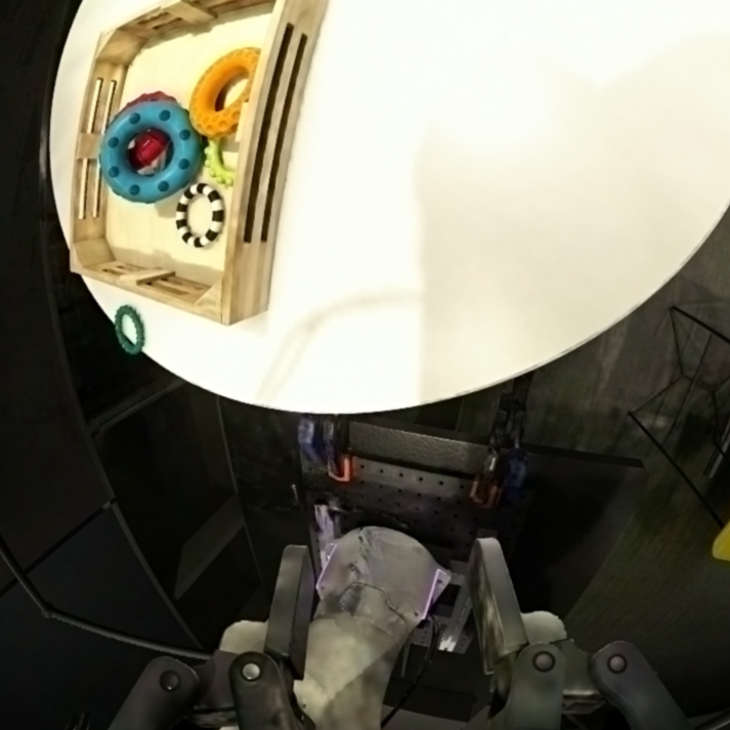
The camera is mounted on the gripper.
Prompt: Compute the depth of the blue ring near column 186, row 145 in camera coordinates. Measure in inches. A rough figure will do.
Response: 10 in

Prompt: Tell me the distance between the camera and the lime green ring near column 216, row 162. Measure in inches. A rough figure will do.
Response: 10 in

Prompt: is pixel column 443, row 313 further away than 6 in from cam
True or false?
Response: true

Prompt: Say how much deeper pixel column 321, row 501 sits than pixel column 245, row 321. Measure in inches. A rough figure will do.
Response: 6 in

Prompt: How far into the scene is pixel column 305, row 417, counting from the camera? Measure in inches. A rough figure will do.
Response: 16 in

